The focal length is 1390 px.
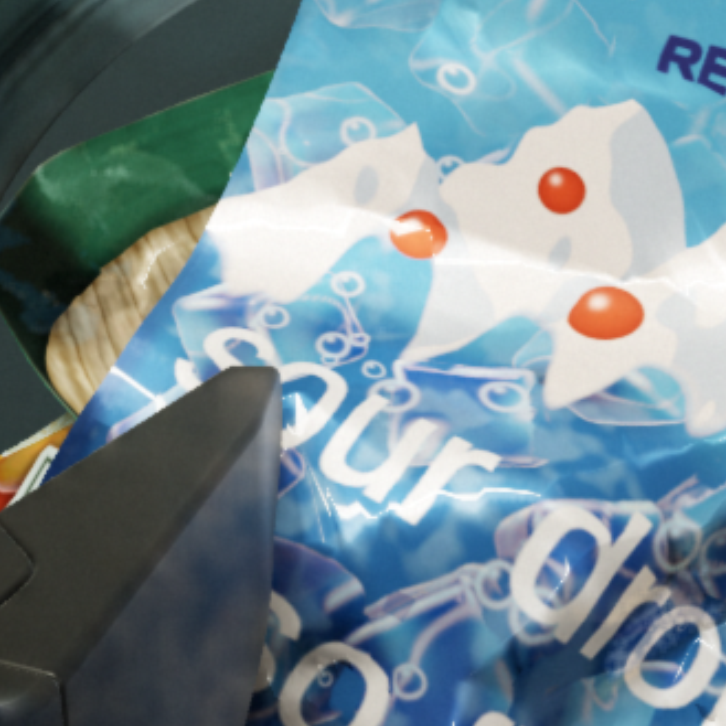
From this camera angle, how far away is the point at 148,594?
73mm

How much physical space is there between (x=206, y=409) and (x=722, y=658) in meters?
0.047

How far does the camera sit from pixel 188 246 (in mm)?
219

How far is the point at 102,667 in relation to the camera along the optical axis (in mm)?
67

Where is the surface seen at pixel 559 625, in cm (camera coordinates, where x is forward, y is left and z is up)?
(10.6, -1.5, -2.0)

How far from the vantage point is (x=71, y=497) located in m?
0.082

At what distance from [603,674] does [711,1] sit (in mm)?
61

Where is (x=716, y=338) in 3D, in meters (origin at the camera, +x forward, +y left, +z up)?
(0.119, -0.030, 0.002)

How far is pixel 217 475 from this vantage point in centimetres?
8.6

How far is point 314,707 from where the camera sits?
4.20 inches

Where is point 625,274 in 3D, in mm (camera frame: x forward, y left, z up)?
(124, -24, 8)

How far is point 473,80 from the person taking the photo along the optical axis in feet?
0.418

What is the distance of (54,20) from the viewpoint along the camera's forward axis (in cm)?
25.2

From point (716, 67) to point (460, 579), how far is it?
0.054 meters

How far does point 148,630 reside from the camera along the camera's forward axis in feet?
0.242
